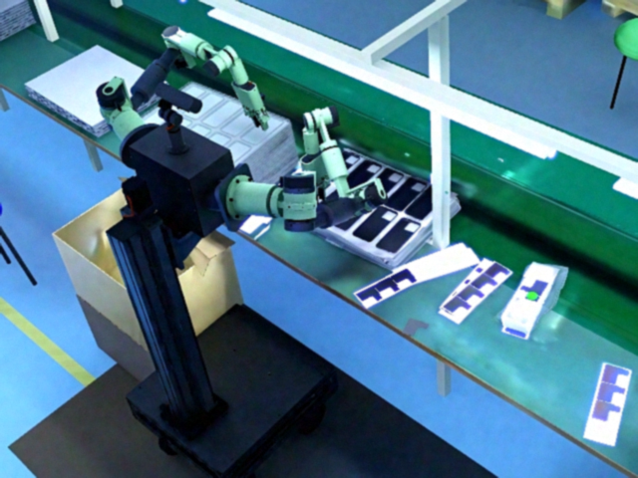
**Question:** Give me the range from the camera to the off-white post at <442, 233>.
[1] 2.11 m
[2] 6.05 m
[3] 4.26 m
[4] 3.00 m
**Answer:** [4] 3.00 m

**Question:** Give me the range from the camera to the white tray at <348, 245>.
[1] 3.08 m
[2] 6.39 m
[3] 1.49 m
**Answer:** [1] 3.08 m

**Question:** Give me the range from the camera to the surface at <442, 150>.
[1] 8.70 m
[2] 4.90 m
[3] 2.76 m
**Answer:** [3] 2.76 m

